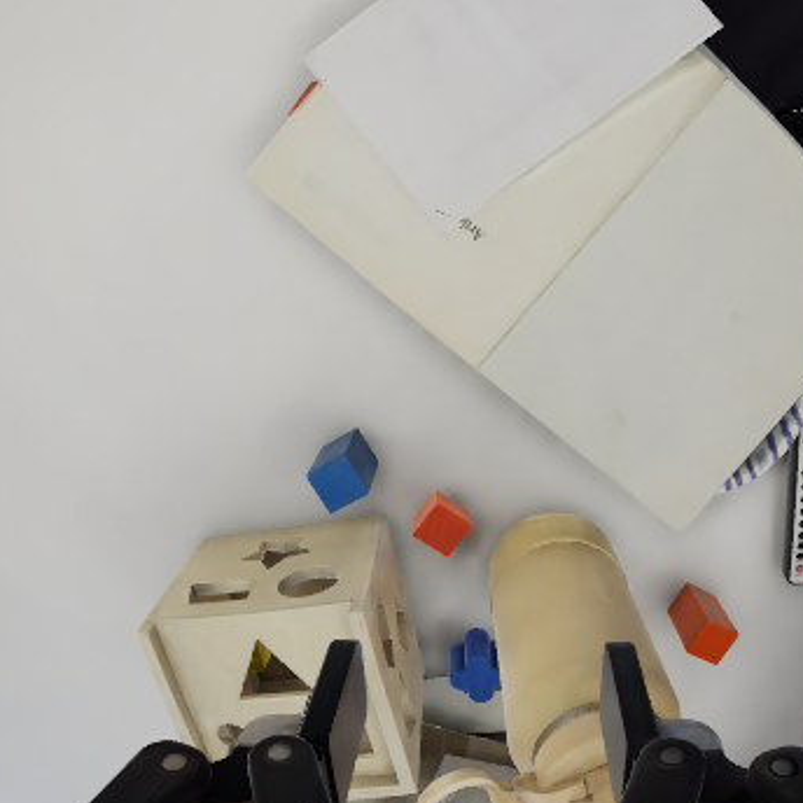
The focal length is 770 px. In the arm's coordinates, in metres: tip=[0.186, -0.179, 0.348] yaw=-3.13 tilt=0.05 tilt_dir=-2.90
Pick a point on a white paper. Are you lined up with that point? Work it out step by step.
White paper: pixel (496, 1)
Spot straight below the gripper: (466, 357)
Gap right in the picture ≈ 0.019 m
Gap up in the picture ≈ 0.226 m
Picture right, in the arm's axes = (cos(yaw), sin(yaw)) = (cos(-3.13), sin(-3.13)) = (-1.000, -0.012)
Picture up, in the arm's axes = (-sin(yaw), cos(yaw)) = (0.012, -1.000)
Move = gap right × picture right + gap up × picture up = 0.019 × (-1.000, -0.012) + 0.226 × (0.012, -1.000) = (-0.016, -0.226) m
Goal = tip + move = (0.186, -0.179) + (-0.016, -0.226) = (0.170, -0.405) m
Length of the move = √((-0.016)² + (-0.226)²) = 0.227 m
Lined up (within 0.02 m)? 0.227 ≥ 0.02, so no
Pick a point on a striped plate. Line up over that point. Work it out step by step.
Striped plate: pixel (762, 456)
Spot straight below the gripper: (466, 357)
Gap right in the picture ≈ 0.199 m
Gap up in the picture ≈ -0.064 m
Picture right, in the arm's axes = (cos(yaw), sin(yaw)) = (cos(-3.13), sin(-3.13)) = (-1.000, -0.012)
Picture up, in the arm's axes = (-sin(yaw), cos(yaw)) = (0.012, -1.000)
Move = gap right × picture right + gap up × picture up = 0.199 × (-1.000, -0.012) + (-0.064) × (0.012, -1.000) = (-0.200, 0.062) m
Goal = tip + move = (0.186, -0.179) + (-0.200, 0.062) = (-0.014, -0.117) m
Length of the move = √((-0.200)² + 0.062²) = 0.209 m
Already lined up (within 0.02 m)? 0.209 ≥ 0.02, so no
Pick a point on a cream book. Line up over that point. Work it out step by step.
Cream book: pixel (668, 332)
Spot straight below the gripper: (466, 357)
Gap right in the picture ≈ 0.125 m
Gap up in the picture ≈ 0.024 m
Picture right, in the arm's axes = (cos(yaw), sin(yaw)) = (cos(-3.13), sin(-3.13)) = (-1.000, -0.012)
Picture up, in the arm's axes = (-sin(yaw), cos(yaw)) = (0.012, -1.000)
Move = gap right × picture right + gap up × picture up = 0.125 × (-1.000, -0.012) + 0.024 × (0.012, -1.000) = (-0.125, -0.026) m
Goal = tip + move = (0.186, -0.179) + (-0.125, -0.026) = (0.061, -0.205) m
Length of the move = √((-0.125)² + (-0.026)²) = 0.128 m
Already lined up (within 0.02 m)? 0.128 ≥ 0.02, so no
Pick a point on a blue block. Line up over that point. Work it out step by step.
Blue block: pixel (332, 465)
Spot straight below the gripper: (466, 357)
Gap right in the picture ≈ -0.083 m
Gap up in the picture ≈ -0.054 m
Picture right, in the arm's axes = (cos(yaw), sin(yaw)) = (cos(-3.13), sin(-3.13)) = (-1.000, -0.012)
Picture up, in the arm's axes = (-sin(yaw), cos(yaw)) = (0.012, -1.000)
Move = gap right × picture right + gap up × picture up = -0.083 × (-1.000, -0.012) + (-0.054) × (0.012, -1.000) = (0.082, 0.055) m
Goal = tip + move = (0.186, -0.179) + (0.082, 0.055) = (0.268, -0.124) m
Length of the move = √(0.082² + 0.055²) = 0.099 m
Already lined up (within 0.02 m)? 0.099 ≥ 0.02, so no
